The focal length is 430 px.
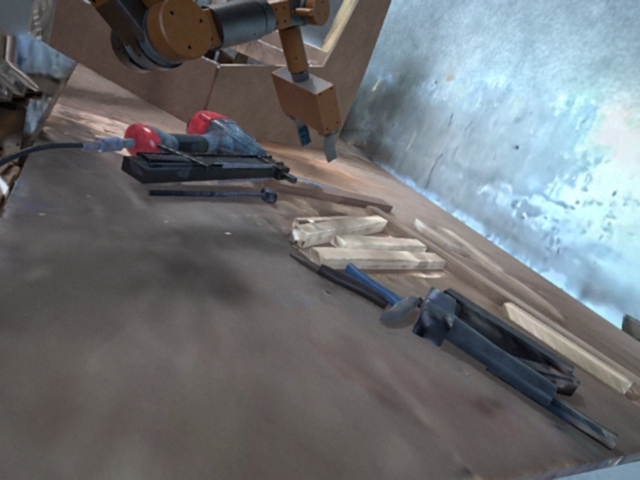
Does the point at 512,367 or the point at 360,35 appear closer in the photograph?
the point at 512,367

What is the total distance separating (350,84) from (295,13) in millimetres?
1025

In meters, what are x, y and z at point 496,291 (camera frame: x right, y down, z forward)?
(0.343, 0.100, 0.818)

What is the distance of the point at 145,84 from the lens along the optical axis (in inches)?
48.11

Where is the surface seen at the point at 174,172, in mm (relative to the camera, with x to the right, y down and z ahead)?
(-216, -101, 650)

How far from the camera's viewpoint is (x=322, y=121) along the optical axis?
32.31 inches

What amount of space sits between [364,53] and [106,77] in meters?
0.904

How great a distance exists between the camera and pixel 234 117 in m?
1.242

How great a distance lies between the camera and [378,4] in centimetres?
155.2

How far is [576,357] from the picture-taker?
681mm

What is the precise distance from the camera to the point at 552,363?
56.1 cm

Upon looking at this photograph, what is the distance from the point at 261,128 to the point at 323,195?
494mm

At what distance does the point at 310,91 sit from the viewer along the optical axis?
79.3 cm

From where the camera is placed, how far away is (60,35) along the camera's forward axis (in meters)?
1.373

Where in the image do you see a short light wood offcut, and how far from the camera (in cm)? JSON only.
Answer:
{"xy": [603, 373], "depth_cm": 65.5}

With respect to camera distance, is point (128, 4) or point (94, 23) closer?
point (128, 4)

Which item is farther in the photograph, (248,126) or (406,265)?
(248,126)

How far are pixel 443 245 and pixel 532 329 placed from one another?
0.344 metres
